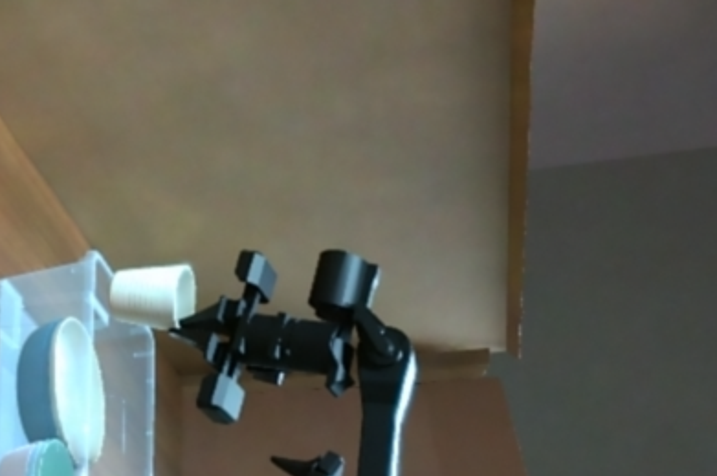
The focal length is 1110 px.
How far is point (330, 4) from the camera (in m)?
1.289
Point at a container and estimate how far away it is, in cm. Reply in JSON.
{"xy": [55, 442], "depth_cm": 130.1}
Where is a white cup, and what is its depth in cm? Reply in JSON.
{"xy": [156, 288], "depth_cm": 122.2}
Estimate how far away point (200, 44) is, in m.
1.351
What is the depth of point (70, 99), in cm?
144.5
